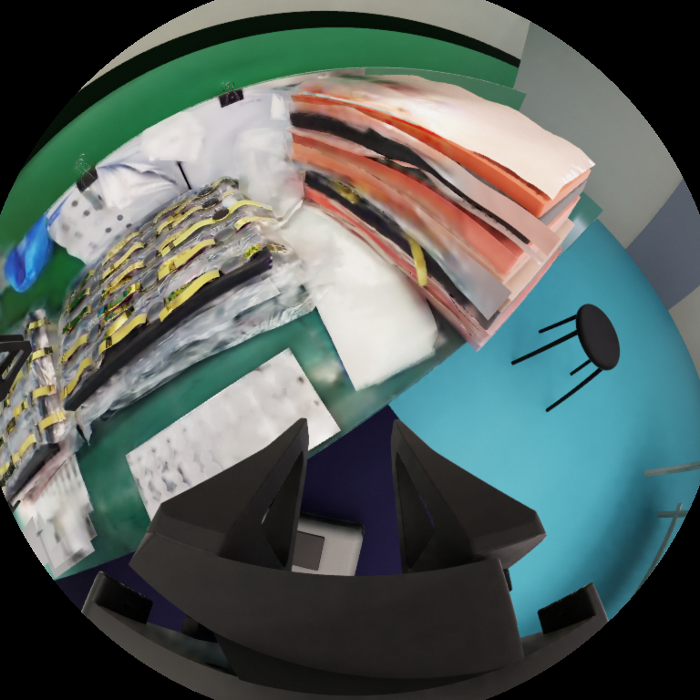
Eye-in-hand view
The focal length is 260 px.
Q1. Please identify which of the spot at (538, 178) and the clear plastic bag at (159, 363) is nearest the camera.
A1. The spot at (538, 178)

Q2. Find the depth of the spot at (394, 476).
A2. 99mm

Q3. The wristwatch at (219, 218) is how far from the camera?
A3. 396mm

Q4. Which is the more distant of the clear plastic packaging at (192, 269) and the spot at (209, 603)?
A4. The clear plastic packaging at (192, 269)

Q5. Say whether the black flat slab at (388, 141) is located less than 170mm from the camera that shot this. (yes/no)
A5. No

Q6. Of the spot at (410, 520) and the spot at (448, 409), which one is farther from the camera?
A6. The spot at (448, 409)

